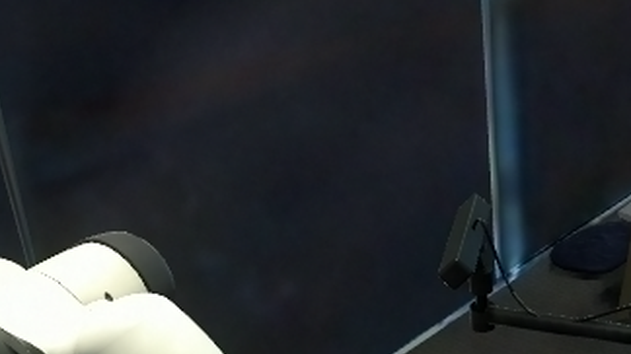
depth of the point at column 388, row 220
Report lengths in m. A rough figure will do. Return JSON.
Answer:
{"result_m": 3.2}
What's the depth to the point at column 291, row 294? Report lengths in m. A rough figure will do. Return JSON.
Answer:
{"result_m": 3.0}
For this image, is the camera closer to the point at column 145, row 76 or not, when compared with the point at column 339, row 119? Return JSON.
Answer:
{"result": true}
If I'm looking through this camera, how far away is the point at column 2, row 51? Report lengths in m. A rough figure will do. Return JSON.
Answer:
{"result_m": 2.3}
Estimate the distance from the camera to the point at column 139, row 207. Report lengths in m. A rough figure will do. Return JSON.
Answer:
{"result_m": 2.6}
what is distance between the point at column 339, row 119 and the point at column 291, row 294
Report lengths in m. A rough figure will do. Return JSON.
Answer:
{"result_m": 0.5}
